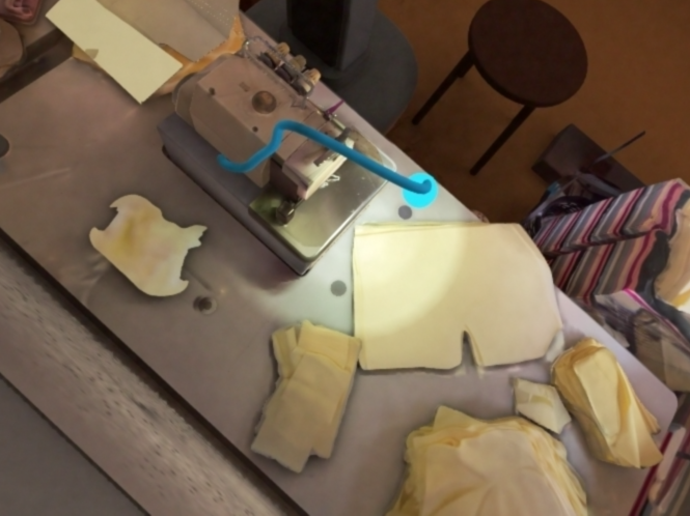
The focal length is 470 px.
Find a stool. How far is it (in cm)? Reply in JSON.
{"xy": [540, 59], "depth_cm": 132.7}
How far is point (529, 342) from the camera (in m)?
0.793
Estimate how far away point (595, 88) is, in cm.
194.4
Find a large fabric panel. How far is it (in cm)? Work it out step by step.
Location: (508, 299)
Opposite edges: (456, 223), (459, 363)
Size in pixels = √((459 - 456)² + (363 - 223)²) = 140 px
Real size ≈ 23.7 cm
Depth = focal length × real size / size in pixels = 470 × 23.7 / 140 = 79.6 cm
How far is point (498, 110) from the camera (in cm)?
180.1
